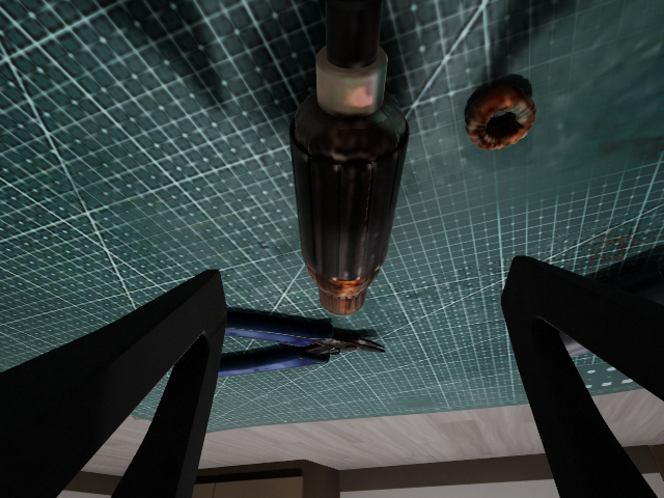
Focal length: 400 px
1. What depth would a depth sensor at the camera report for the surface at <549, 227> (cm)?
15.4 cm
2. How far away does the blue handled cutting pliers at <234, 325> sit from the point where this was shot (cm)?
20.0 cm
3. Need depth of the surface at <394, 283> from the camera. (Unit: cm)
18.6 cm
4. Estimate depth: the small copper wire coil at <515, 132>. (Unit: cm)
11.0 cm
